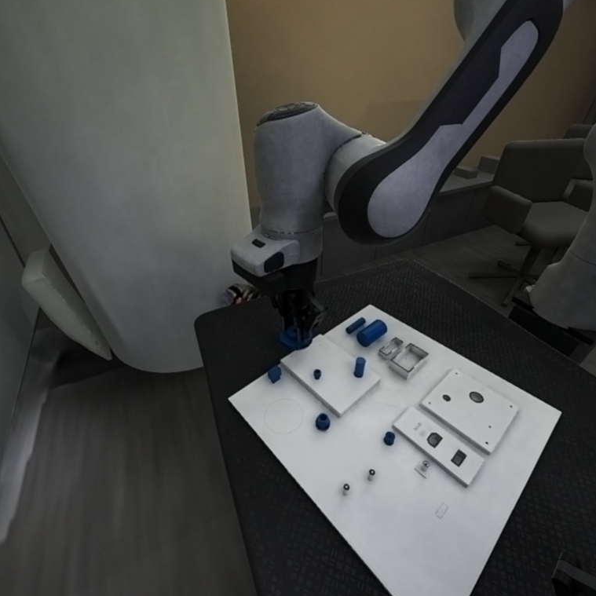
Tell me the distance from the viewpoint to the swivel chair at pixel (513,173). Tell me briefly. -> Its depth is about 1807mm.
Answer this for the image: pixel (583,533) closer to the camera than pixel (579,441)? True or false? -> True
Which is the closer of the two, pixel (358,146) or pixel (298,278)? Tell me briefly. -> Should be pixel (358,146).
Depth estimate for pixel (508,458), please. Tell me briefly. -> 421mm, roughly.
